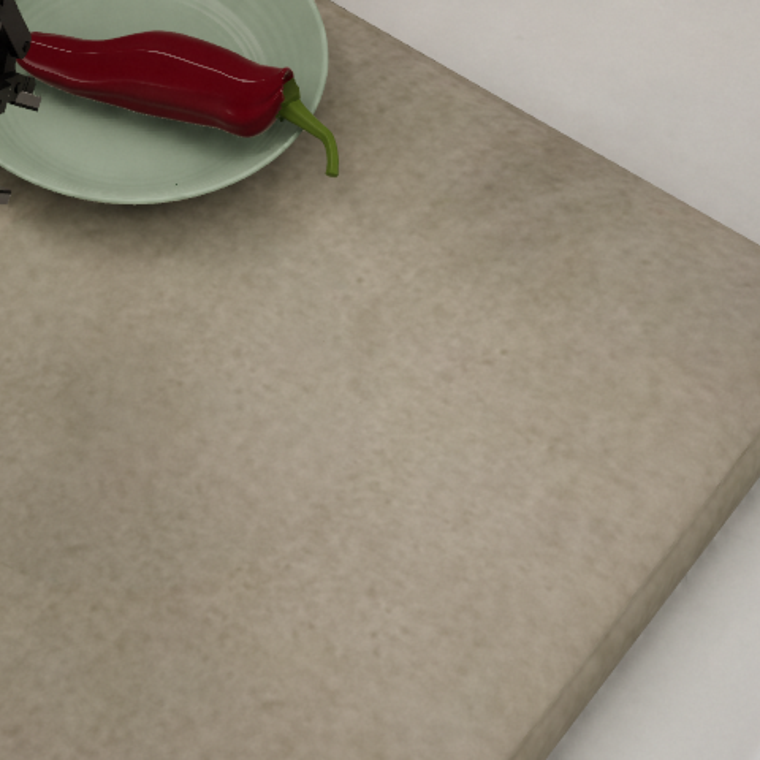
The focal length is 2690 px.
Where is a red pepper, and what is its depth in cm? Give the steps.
Location: (178, 60)
Edge pixels: (176, 120), (202, 39)
Size in pixels = √((202 − 176)² + (120 − 39)²) = 85 px
Real size ≈ 4.1 cm
Distance = focal length × real size / size in pixels = 2690 × 4.1 / 85 = 129.8 cm
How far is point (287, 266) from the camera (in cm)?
129.3
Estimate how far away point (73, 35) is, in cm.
136.1
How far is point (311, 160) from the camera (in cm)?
133.2
